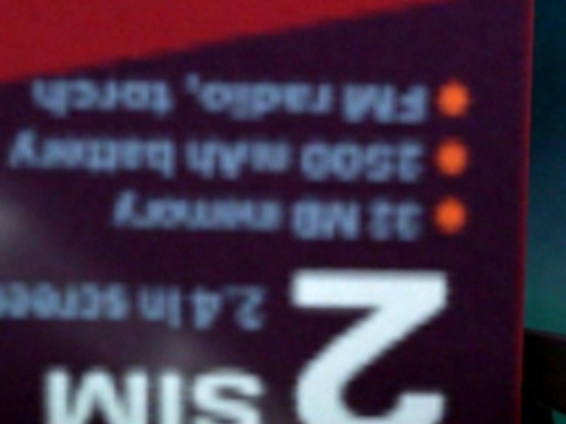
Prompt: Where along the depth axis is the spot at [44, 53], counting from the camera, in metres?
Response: 0.079

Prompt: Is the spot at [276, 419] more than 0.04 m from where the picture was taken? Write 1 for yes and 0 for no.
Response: 1

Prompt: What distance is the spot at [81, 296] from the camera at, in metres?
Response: 0.079

